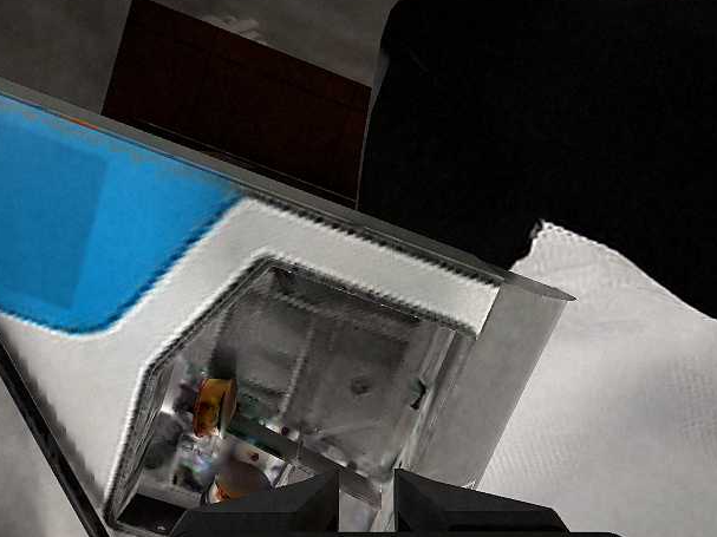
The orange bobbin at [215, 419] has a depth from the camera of 15.5 cm.
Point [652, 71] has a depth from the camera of 22.0 cm.
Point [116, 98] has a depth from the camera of 86.6 cm.
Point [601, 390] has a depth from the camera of 29.0 cm.
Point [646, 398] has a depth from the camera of 29.4 cm.
